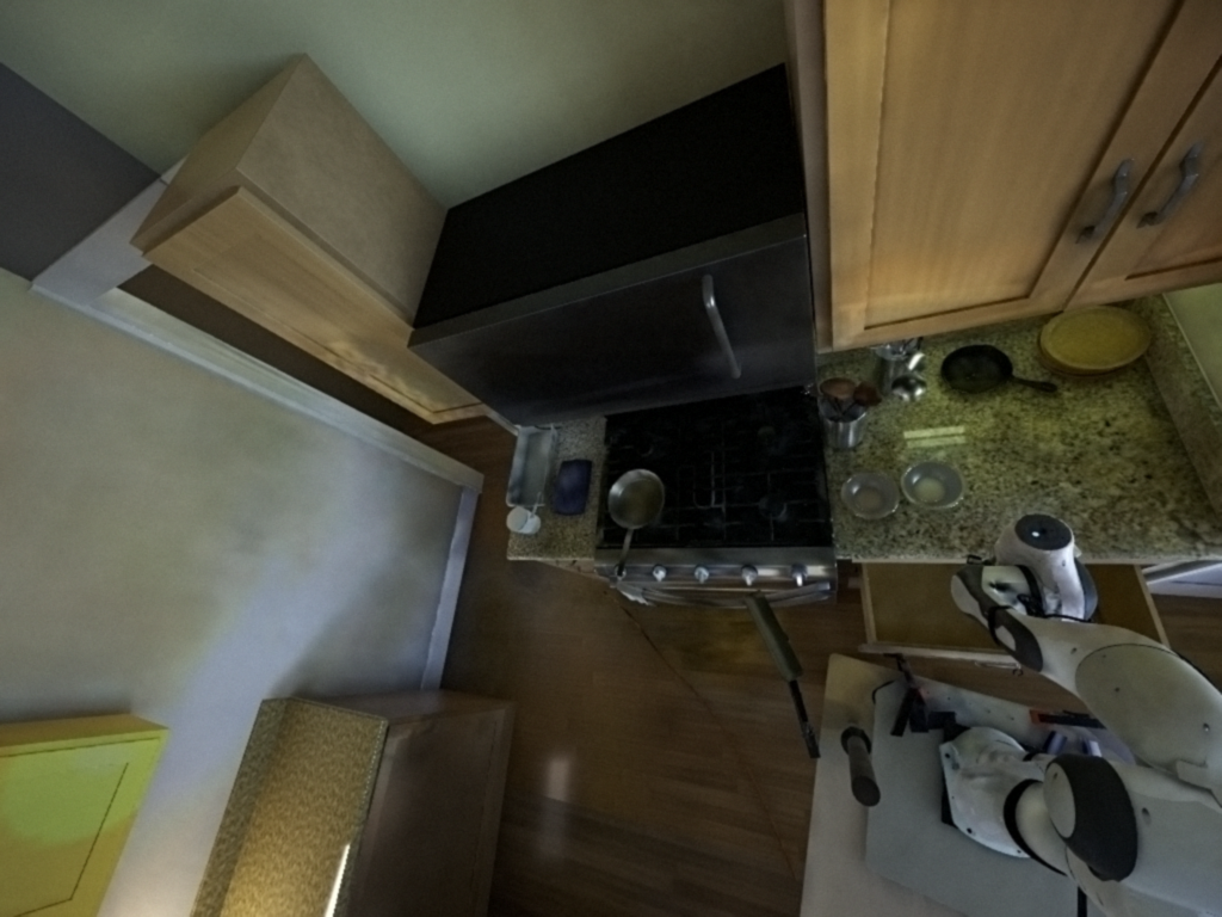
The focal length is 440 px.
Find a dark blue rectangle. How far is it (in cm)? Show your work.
Location: (563, 496)
Opposite edges: (568, 515), (575, 459)
Size in the image = sqrt((575 - 568)^2 + (515 - 459)^2) = 56 px
True size: about 21.8 cm
Depth = focal length * true size / size in the image = 440 * 21.8 / 56 = 171.3 cm
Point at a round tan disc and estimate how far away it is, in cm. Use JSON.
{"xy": [1115, 328], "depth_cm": 108.5}
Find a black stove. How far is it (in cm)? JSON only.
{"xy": [605, 462], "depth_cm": 165.7}
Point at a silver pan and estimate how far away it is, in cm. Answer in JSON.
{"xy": [636, 488], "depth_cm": 154.0}
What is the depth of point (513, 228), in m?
0.89
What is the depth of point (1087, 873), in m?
0.50
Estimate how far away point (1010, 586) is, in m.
0.74
